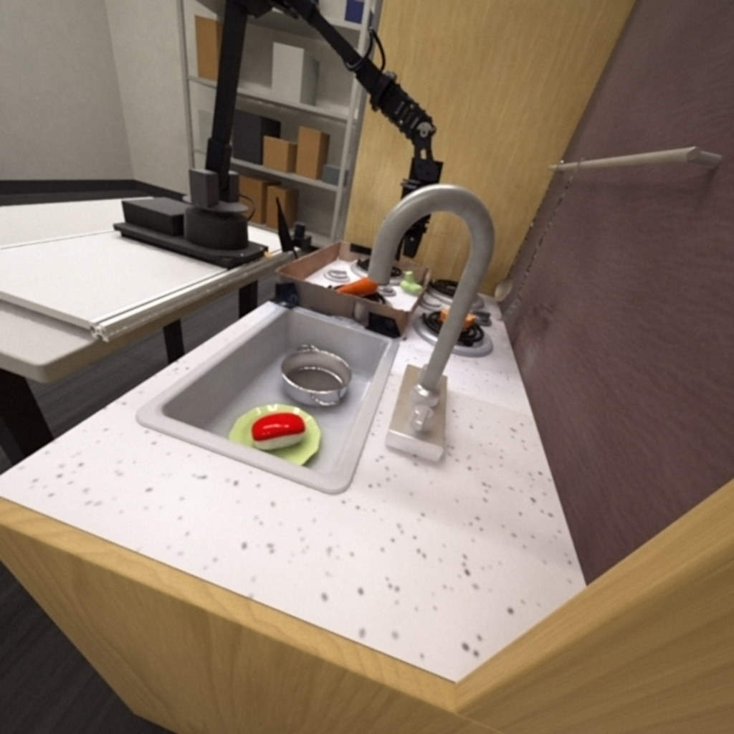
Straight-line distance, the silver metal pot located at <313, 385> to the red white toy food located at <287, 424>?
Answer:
approximately 11.6 centimeters
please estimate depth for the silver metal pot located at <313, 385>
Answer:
approximately 43.8 centimeters
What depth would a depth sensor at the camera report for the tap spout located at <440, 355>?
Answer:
approximately 29.6 centimeters
